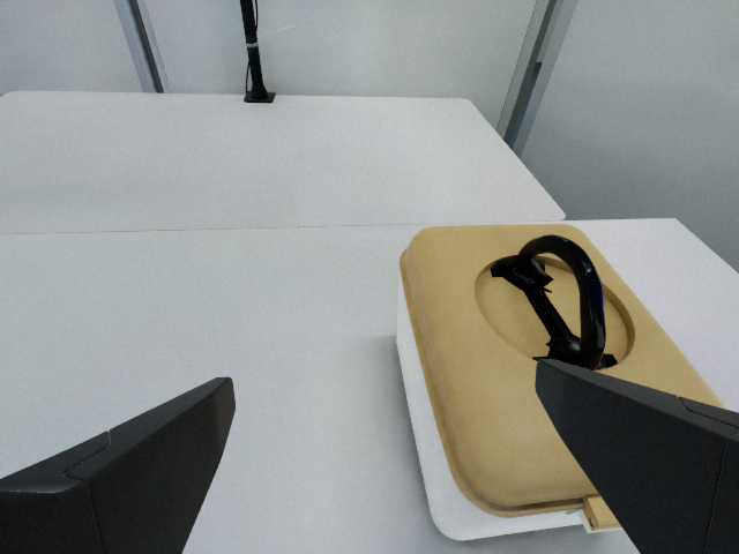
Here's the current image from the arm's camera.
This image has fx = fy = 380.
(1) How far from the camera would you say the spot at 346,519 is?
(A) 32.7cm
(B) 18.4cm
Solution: (A)
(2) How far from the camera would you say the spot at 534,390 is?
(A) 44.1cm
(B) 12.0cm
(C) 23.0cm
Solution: (C)
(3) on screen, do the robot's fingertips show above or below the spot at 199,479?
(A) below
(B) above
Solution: (B)
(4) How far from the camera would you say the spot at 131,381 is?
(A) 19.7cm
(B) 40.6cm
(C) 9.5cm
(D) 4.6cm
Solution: (B)
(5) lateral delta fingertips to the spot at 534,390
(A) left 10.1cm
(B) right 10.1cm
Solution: (B)
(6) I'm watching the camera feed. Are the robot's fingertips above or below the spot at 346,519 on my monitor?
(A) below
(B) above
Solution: (B)
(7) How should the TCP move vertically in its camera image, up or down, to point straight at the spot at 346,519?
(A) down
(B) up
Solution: (A)
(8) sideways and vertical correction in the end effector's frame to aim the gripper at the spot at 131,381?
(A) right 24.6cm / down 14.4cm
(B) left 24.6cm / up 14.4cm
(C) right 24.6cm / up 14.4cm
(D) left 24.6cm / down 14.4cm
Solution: (D)
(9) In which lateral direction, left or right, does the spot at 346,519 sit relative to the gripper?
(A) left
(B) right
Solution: (A)
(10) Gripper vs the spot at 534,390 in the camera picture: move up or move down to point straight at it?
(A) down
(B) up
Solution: (A)
